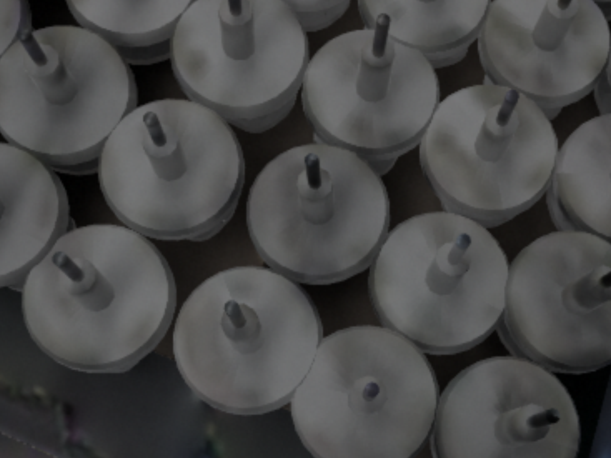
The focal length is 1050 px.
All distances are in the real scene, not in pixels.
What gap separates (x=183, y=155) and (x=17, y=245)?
0.147 ft

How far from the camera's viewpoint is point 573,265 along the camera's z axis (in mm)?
258

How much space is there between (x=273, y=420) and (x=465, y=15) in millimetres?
119

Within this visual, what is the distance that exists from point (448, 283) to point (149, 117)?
79mm

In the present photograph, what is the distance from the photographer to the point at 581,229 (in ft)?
0.869

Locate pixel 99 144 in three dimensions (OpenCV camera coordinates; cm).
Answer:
(-5.1, -2.1, 26.8)

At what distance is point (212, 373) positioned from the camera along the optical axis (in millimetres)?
253

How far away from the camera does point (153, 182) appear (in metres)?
0.265

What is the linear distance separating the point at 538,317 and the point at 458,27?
0.264 ft

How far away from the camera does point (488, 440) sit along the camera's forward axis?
247mm

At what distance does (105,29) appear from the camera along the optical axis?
10.83 inches

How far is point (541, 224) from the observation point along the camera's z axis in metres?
0.289

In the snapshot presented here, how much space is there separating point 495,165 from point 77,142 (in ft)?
0.346

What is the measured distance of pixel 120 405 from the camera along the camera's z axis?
0.279m

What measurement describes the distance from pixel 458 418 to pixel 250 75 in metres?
0.102

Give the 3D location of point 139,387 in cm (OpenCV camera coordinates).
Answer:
(-4.3, 4.1, 28.1)

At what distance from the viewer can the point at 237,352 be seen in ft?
0.833

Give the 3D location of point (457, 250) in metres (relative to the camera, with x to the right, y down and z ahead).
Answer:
(0.033, 0.005, 0.228)
